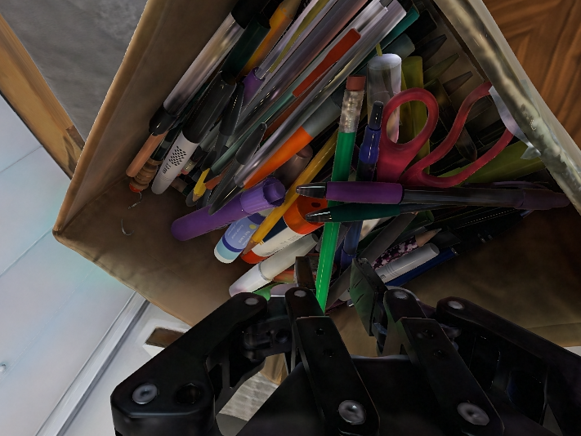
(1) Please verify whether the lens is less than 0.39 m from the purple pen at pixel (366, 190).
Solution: yes
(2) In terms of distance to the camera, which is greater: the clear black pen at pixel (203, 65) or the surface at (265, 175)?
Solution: surface at (265, 175)
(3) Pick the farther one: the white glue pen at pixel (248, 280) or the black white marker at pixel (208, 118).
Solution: white glue pen
